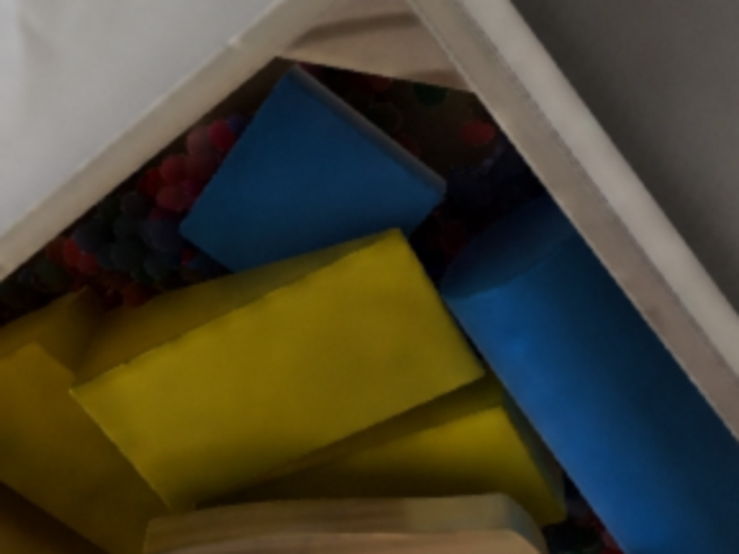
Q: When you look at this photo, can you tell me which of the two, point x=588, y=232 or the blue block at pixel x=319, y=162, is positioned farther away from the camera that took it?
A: the blue block at pixel x=319, y=162
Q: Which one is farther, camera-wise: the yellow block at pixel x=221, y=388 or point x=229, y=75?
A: the yellow block at pixel x=221, y=388
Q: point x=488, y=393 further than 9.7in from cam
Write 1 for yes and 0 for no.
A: 0
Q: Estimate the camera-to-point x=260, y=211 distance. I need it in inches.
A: about 6.1in
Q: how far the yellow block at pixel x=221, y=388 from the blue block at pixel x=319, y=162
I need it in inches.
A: about 1.6in
